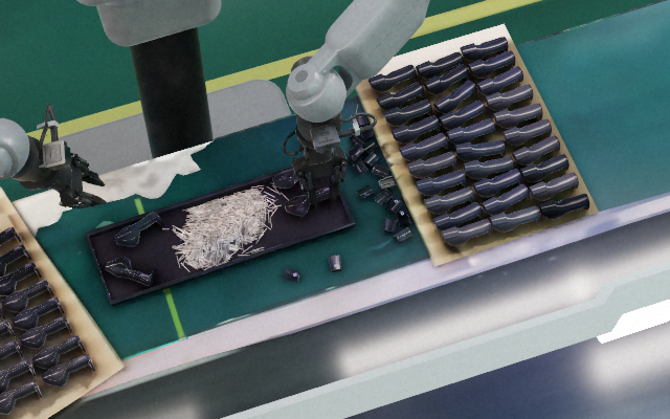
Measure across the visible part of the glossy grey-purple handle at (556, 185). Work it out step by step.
Physical span ≈ 9.3 cm
Edge pixels: (531, 195), (577, 177)
Apparent span = √((577 − 531)² + (195 − 177)²) = 49 px
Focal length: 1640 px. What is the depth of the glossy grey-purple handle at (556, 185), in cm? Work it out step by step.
Depth = focal length × physical span ÷ apparent span = 1640 × 9.3 ÷ 49 = 311.3 cm
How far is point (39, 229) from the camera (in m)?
2.955
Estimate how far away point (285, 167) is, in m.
3.014
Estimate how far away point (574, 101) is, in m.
3.077
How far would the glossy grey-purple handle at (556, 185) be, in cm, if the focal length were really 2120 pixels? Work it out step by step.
Depth = focal length × physical span ÷ apparent span = 2120 × 9.3 ÷ 49 = 402.4 cm
